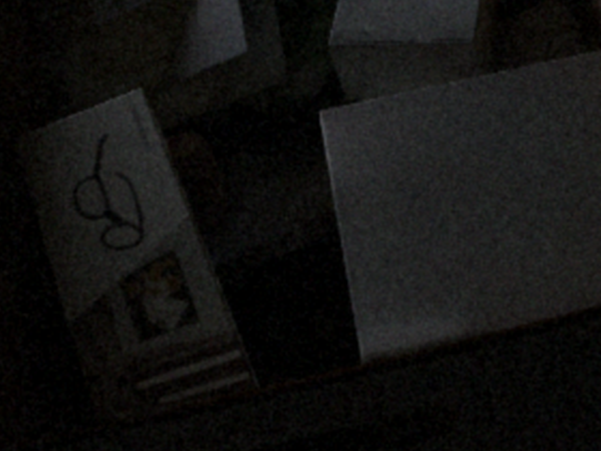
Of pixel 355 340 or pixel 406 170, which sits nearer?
pixel 406 170

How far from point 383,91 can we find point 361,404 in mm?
212

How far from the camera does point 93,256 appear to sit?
0.58 metres

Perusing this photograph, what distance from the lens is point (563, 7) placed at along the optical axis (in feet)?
2.19

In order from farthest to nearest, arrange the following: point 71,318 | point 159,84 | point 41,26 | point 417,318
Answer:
1. point 41,26
2. point 159,84
3. point 71,318
4. point 417,318

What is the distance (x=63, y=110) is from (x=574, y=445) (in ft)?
1.10

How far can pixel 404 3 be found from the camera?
0.64 m

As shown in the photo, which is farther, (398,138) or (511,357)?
(398,138)

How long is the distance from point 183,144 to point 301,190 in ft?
0.24

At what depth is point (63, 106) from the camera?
2.320ft

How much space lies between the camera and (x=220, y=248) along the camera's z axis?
0.71 m

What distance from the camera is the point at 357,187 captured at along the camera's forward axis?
1.873 feet

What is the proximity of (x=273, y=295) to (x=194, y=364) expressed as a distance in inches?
7.71

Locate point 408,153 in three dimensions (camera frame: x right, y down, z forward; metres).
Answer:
(0.051, -0.034, 0.577)

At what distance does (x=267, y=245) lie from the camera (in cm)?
69.5

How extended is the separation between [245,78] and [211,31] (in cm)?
3.3

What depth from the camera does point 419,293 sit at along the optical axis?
0.54 meters

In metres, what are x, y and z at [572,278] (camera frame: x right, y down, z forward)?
(0.115, 0.022, 0.528)

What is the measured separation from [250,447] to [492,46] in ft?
0.88

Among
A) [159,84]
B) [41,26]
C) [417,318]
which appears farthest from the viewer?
[41,26]

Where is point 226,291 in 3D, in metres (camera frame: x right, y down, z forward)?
(-0.044, 0.039, 0.745)

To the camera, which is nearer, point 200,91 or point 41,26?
point 200,91

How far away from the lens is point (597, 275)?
1.728ft
